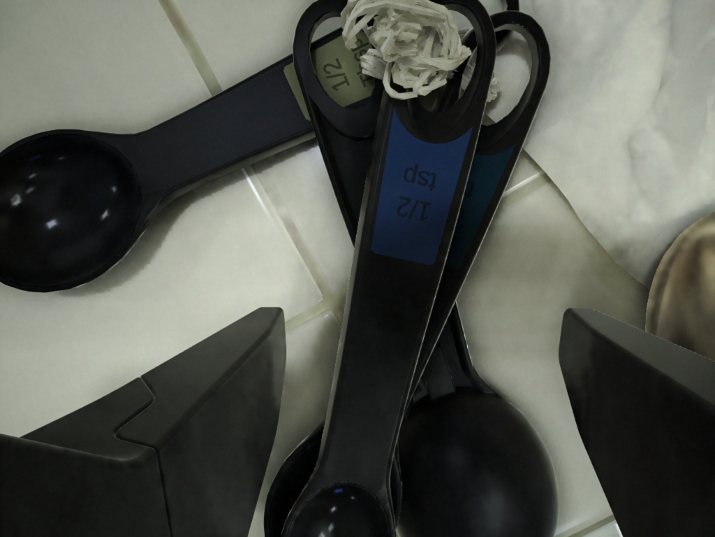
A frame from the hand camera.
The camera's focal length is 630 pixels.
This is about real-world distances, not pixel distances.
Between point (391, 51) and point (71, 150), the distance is 8.4 centimeters.
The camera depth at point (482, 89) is 12.7 centimeters.
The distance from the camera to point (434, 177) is 12.7 centimeters.
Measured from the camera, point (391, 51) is 11.3 centimeters away.
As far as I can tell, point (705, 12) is 13.7 centimeters from the camera.
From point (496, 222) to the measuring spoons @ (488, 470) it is 5.7 centimeters.
